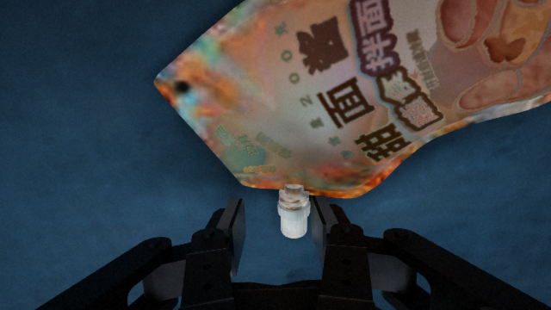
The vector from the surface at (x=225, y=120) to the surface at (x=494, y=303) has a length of 11.5 centimeters.
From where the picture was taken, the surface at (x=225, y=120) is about 14.1 centimeters away.
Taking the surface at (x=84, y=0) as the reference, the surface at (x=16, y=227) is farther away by 5.5 centimeters.
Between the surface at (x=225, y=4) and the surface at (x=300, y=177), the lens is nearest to the surface at (x=225, y=4).
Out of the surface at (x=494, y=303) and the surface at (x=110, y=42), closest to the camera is the surface at (x=494, y=303).
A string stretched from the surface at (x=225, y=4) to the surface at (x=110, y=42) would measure 5.6 centimeters.
